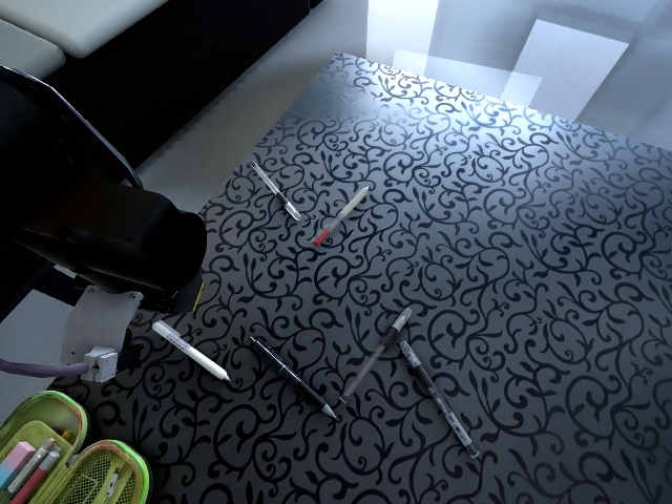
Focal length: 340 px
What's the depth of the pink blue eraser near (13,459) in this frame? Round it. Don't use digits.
Thirty-nine centimetres
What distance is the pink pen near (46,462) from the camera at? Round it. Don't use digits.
Thirty-nine centimetres
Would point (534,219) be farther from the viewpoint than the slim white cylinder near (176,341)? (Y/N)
Y
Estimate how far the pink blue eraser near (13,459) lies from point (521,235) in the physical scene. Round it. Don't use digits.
Seventy-two centimetres
